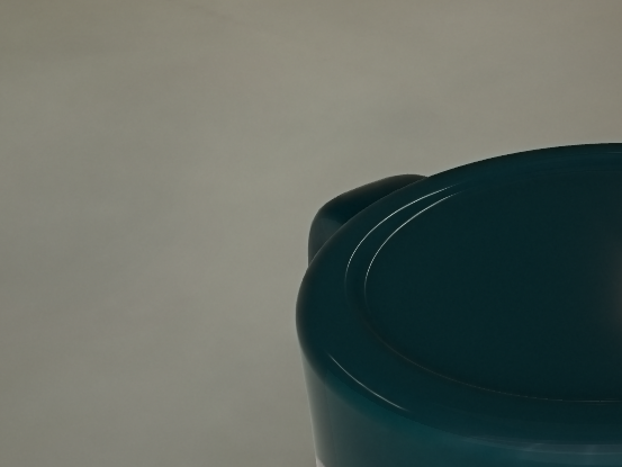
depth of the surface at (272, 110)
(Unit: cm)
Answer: 52.6
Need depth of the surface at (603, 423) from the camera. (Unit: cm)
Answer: 14.0
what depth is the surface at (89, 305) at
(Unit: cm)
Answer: 38.1
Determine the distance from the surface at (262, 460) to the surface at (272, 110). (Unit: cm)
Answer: 26.2
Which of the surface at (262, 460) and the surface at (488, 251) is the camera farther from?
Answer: surface at (262, 460)
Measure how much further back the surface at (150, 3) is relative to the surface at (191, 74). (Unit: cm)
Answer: 15.0
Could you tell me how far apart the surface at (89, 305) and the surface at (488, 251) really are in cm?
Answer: 22.1
